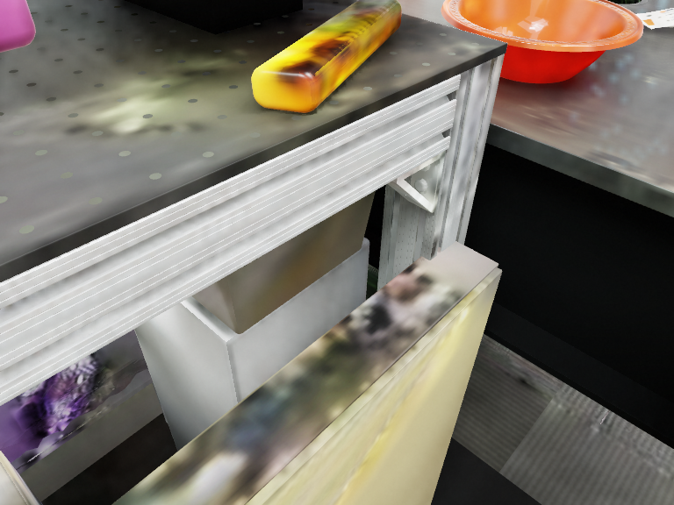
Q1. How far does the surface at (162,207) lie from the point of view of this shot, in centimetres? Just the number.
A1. 20.8

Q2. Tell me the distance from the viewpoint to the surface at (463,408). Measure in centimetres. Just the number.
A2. 108.6

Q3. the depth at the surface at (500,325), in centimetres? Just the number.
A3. 55.8

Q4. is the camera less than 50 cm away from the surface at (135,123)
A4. yes

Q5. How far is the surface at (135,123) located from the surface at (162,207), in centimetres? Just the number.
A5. 6.6

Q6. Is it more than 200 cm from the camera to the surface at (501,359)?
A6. no

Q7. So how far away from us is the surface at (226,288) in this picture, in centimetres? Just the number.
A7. 39.1

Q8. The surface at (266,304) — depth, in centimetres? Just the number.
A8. 44.1

